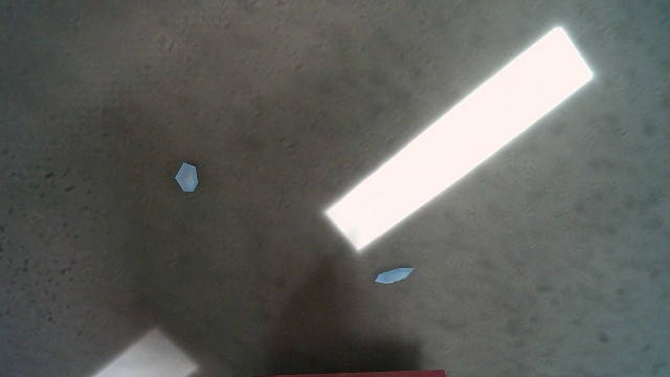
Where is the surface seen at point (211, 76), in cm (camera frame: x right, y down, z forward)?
(-3.5, -3.2, 15.4)

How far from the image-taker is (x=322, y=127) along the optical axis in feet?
0.52

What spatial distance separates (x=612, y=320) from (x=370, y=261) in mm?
85

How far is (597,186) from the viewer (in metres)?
0.17

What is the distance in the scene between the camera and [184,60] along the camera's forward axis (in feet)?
0.50

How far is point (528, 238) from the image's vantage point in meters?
0.17

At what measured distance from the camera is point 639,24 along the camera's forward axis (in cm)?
15.3

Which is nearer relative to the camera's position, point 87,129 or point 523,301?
point 87,129

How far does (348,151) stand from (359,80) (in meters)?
0.02

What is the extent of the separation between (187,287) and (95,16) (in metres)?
0.09

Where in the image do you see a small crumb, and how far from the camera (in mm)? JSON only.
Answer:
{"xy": [190, 184], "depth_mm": 160}

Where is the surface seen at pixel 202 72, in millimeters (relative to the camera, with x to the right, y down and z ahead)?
(-38, -33, 153)

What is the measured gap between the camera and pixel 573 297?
0.18 metres

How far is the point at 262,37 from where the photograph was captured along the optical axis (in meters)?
0.15

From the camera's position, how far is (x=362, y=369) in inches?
7.20

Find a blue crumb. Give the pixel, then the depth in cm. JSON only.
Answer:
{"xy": [394, 278], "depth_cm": 17.1}

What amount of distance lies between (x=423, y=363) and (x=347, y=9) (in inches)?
4.61

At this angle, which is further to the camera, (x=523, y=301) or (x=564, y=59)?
(x=523, y=301)
